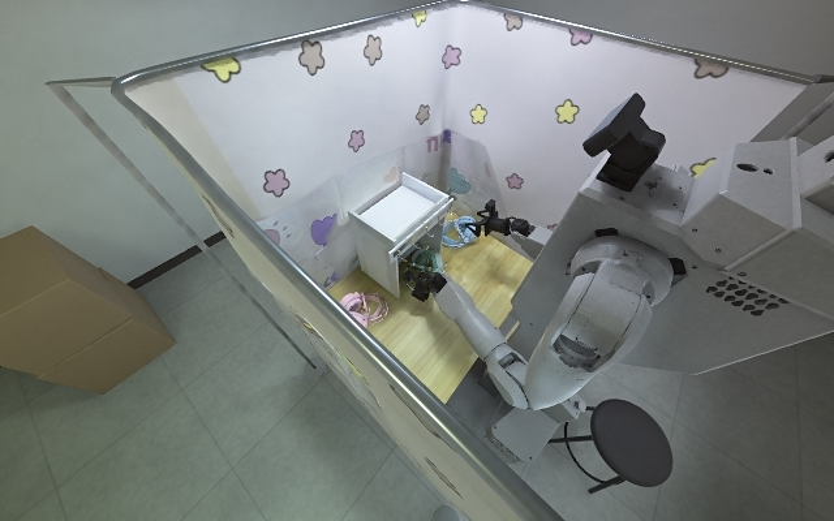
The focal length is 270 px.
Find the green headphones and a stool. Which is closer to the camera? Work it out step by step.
Green headphones: at (420, 255), depth ≈ 129.5 cm
Stool: at (617, 444), depth ≈ 116.9 cm
Compare the depths: 116.9 < 129.5
Closer to the camera: stool
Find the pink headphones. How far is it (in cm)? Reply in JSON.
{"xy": [353, 306], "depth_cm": 117.3}
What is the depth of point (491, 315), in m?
1.218
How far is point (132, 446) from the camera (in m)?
1.493
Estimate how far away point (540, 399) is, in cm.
64.8
